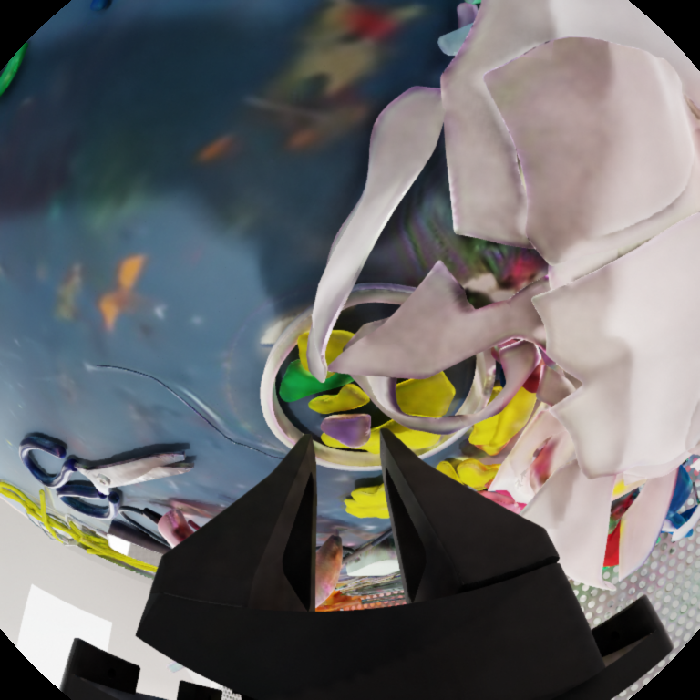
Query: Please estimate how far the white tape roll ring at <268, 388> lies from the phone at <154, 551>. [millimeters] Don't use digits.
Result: two hundred fifty-four millimetres
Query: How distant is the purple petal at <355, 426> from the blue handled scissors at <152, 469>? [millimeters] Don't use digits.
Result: one hundred twenty-two millimetres
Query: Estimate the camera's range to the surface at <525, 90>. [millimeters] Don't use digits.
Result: twenty-four millimetres
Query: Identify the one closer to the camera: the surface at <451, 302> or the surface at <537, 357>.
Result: the surface at <451, 302>
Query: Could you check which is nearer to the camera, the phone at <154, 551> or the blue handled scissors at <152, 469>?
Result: the blue handled scissors
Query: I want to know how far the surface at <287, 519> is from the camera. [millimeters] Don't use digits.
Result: sixty-two millimetres
